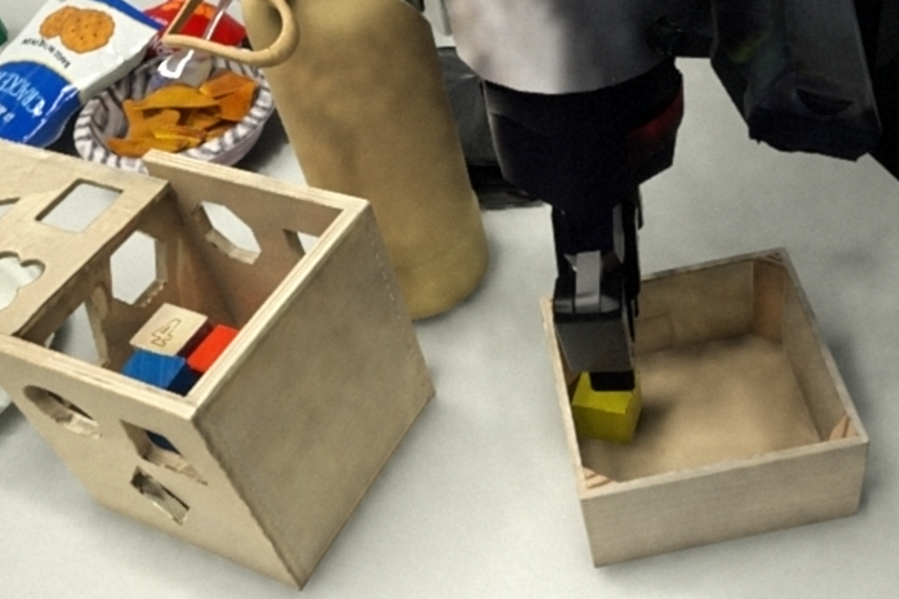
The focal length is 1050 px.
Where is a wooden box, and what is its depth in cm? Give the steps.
Position in the image: (769, 443)
Edge pixels: (682, 266), (738, 538)
Size in the image = √((738 − 682)² + (538 − 266)²) = 278 px
True size ≈ 14.4 cm
Distance = focal length × true size / size in the image = 1050 × 14.4 / 278 = 54.4 cm
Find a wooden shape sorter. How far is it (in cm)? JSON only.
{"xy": [262, 460], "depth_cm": 46.8}
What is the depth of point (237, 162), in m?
0.77
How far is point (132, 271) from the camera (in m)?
0.71
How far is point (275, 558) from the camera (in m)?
0.50
